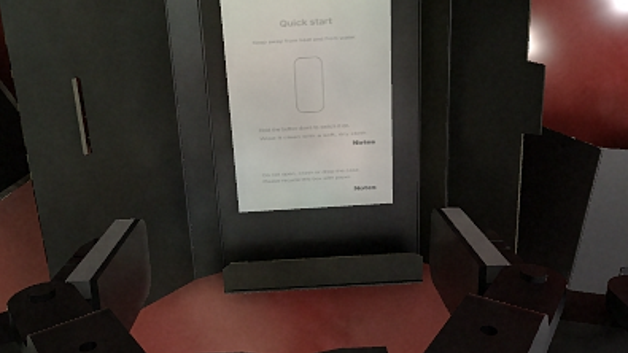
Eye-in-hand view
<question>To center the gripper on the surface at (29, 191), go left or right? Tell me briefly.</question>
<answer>From what I can see, left.</answer>
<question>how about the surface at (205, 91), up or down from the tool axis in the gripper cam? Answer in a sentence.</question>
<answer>Camera frame says up.</answer>
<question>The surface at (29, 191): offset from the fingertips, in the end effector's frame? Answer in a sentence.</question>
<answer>The TCP reaches the surface at (29, 191) after a tool-frame translation of 11.8 cm to the left, 1.6 cm down and 9.4 cm forward.</answer>
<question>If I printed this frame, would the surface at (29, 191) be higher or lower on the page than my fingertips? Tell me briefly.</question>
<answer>In the frame, the surface at (29, 191) appears higher than the fingertips.</answer>
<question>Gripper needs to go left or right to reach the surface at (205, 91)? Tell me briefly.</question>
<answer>My answer: left.</answer>
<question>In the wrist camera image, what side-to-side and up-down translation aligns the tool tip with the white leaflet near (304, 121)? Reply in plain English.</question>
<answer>0.7 cm to the right and 1.6 cm up to line up with the white leaflet near (304, 121).</answer>
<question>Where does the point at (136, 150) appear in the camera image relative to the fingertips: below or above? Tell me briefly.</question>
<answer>In the camera image, the point at (136, 150) is above the fingertips.</answer>
